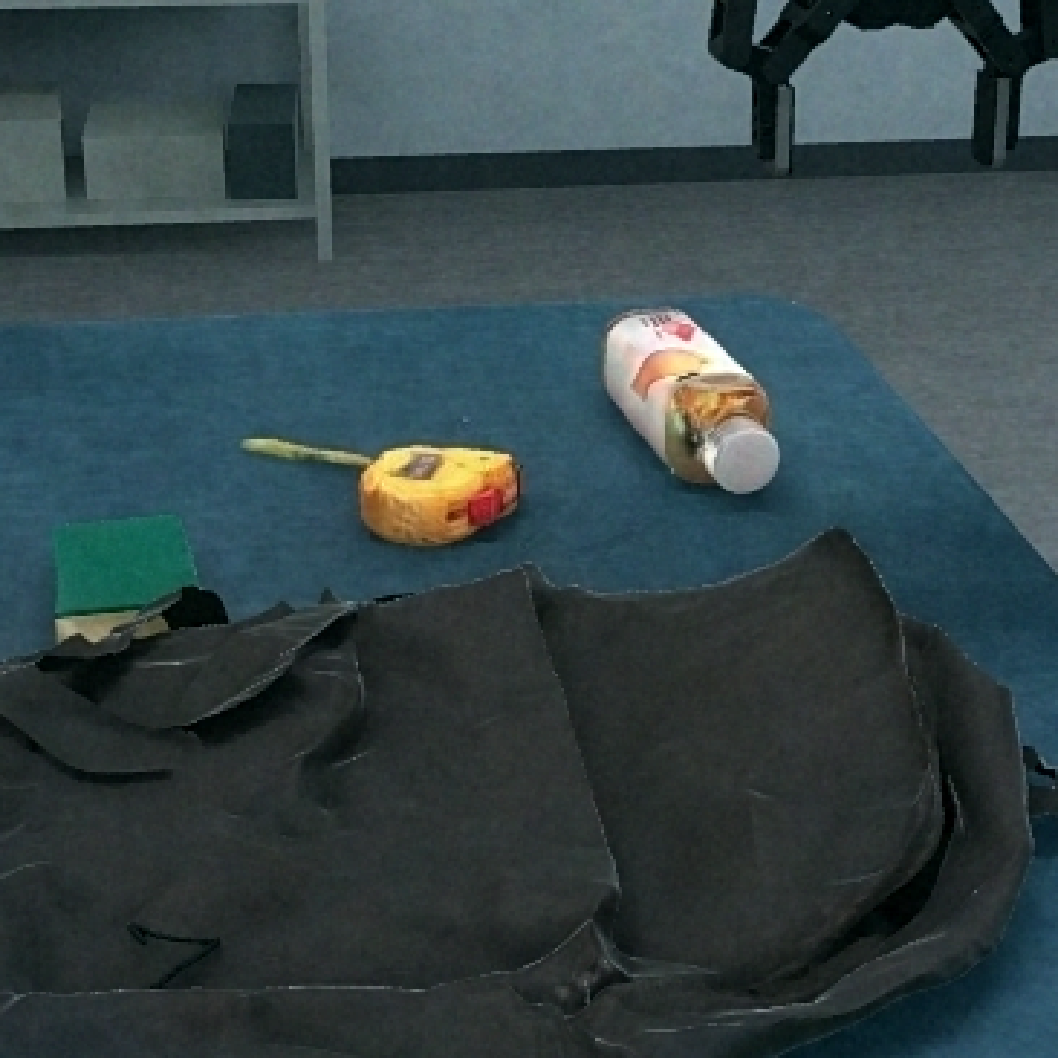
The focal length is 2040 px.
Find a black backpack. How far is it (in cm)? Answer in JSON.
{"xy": [114, 886], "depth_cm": 75.6}
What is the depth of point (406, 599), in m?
0.919
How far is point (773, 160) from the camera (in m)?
0.842
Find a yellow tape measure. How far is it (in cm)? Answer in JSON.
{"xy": [443, 481], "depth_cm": 107.3}
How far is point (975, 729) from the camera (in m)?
0.820
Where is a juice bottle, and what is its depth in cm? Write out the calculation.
Position in the image: (663, 403)
Endpoints: (636, 428), (719, 345)
Span in the image = √((719 - 636)² + (428 - 345)²) = 117 px
True span ≈ 6.9 cm
Depth = focal length · true span / span in the image = 2040 · 6.9 / 117 = 120.3 cm
